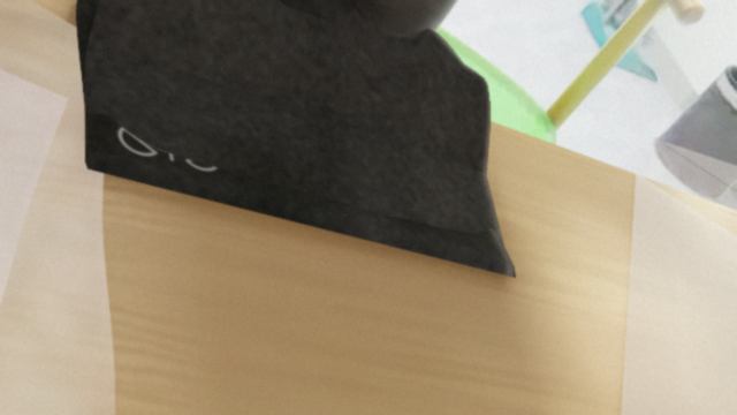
| less depth (the spot at pixel (309, 171) vs the spot at pixel (458, 144)) | spot at pixel (309, 171) |
| shallower of the spot at pixel (554, 118) and the black folded garment at pixel (249, 133) | black folded garment at pixel (249, 133) |
| distance from camera to the spot at pixel (470, 185) (centimetres) | 51.2 |
| farther from camera (the spot at pixel (313, 111) vs the spot at pixel (131, 110)) | spot at pixel (313, 111) |
| direct distance the black folded garment at pixel (249, 133)–the spot at pixel (458, 144) (centimetres) | 12.4 |
